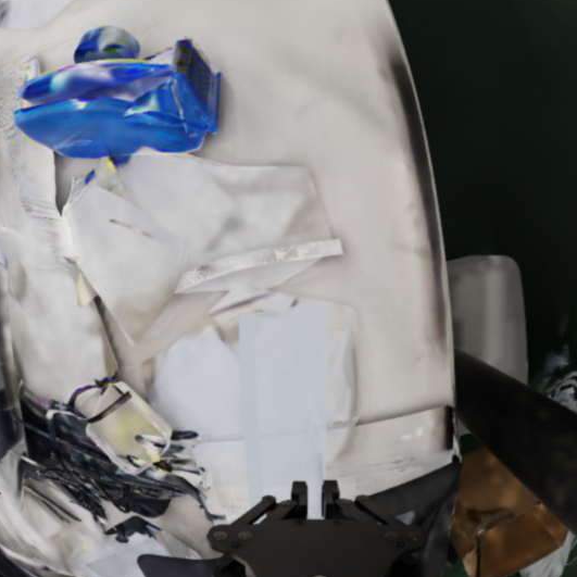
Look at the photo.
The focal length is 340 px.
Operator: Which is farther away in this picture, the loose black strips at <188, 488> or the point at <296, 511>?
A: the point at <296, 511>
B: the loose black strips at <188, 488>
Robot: B
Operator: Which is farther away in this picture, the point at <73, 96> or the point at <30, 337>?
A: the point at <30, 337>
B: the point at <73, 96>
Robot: A
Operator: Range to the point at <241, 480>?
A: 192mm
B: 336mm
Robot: B
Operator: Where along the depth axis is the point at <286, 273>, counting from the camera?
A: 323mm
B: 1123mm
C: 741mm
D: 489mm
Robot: A
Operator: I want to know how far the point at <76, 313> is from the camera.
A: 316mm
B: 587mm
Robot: A
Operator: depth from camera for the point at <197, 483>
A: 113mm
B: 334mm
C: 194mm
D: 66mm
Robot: B
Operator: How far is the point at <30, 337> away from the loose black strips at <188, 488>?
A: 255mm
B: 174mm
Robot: A
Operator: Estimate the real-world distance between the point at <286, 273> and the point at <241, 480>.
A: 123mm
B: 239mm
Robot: B
